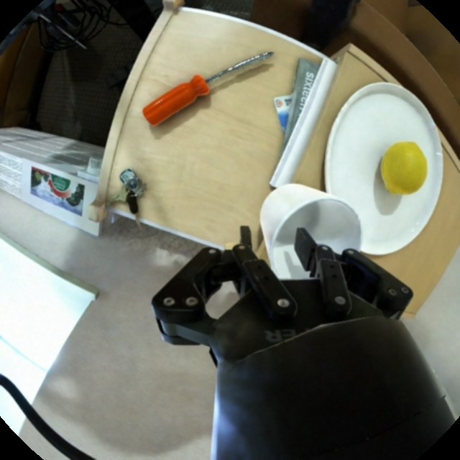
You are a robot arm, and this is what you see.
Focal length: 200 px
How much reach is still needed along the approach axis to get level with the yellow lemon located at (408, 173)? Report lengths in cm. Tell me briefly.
3.0 cm.
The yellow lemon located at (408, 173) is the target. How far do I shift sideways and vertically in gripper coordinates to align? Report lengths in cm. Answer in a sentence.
The alignment correction needed for the yellow lemon located at (408, 173) in the gripper's frame is 17.5 cm right and 6.8 cm up.
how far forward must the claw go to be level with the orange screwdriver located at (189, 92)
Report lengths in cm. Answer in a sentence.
The orange screwdriver located at (189, 92) is 9.2 cm ahead.
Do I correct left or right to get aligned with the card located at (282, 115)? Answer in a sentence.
I'm going with right.
